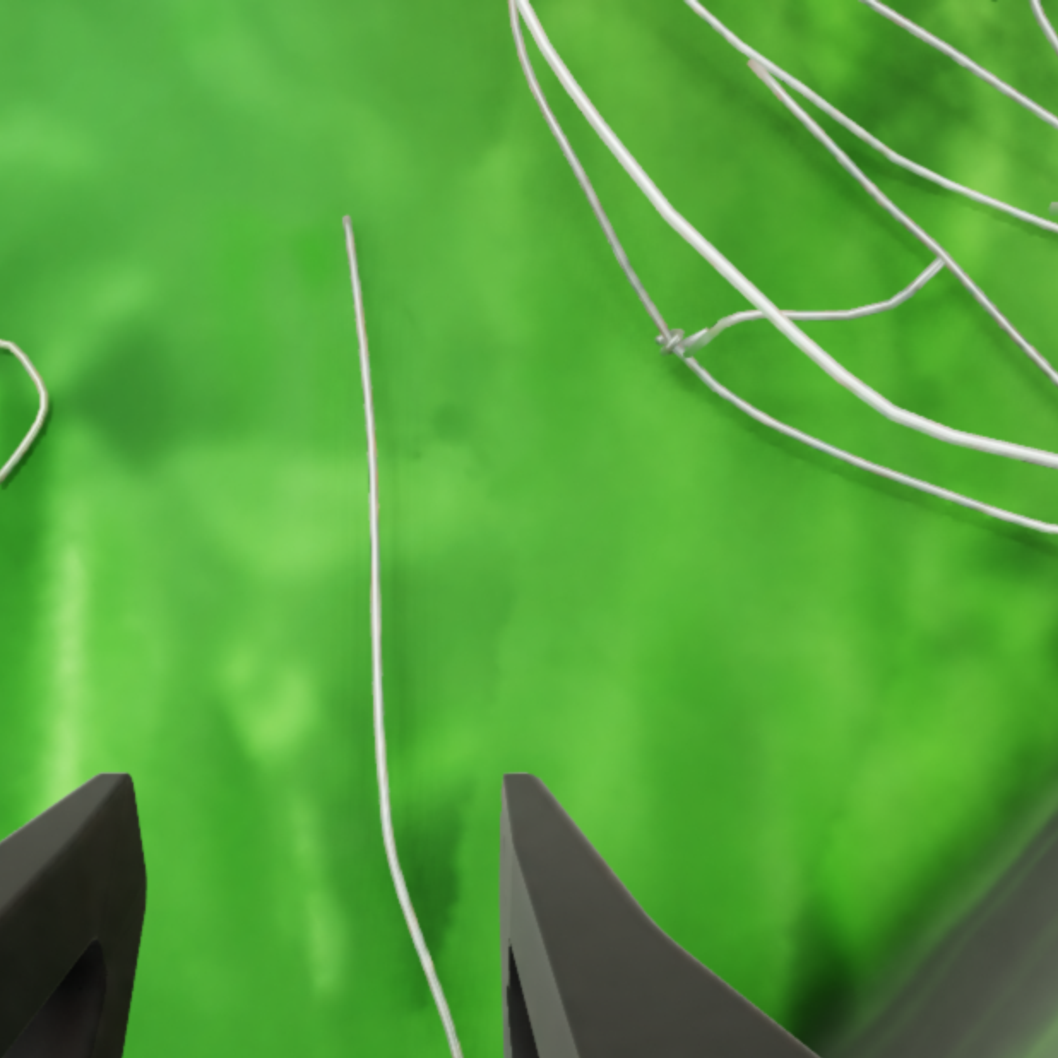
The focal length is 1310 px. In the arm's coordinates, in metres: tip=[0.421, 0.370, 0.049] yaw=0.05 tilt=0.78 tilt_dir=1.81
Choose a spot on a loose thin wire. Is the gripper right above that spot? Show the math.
Loose thin wire: pixel (377, 697)
Spot straight below the gripper: (446, 855)
Error right in the picture ≈ -0.008 m
Error up in the picture ≈ 0.020 m
Picture right, in the arm's axes = (cos(yaw), sin(yaw)) = (cos(0.05), sin(0.05)) = (0.999, 0.050)
Picture up, in the arm's axes = (-sin(yaw), cos(yaw)) = (-0.050, 0.999)
Move = error right × picture right + error up × picture up = -0.008 × (0.999, 0.050) + 0.020 × (-0.050, 0.999) = (-0.009, 0.020) m
New position = tip + move = (0.421, 0.370) + (-0.009, 0.020) = (0.412, 0.390) m
Distance to move = √((-0.009)² + 0.020²) = 0.022 m
Lined up (within 0.02 m)? 0.022 ≥ 0.02, so no
